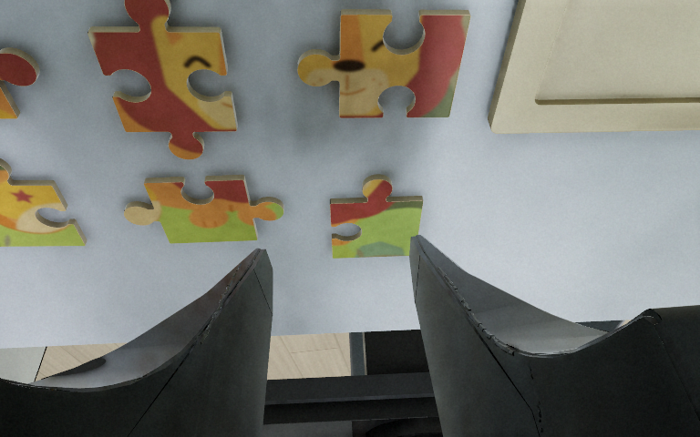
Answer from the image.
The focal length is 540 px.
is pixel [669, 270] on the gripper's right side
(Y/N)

Y.

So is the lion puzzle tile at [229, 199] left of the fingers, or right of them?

Left.

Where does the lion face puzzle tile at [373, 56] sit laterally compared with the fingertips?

Right: 11 mm.

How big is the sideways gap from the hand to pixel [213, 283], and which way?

Left: 48 mm.

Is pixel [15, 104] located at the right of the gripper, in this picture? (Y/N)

N.

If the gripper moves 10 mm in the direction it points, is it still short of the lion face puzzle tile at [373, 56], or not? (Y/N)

Y.

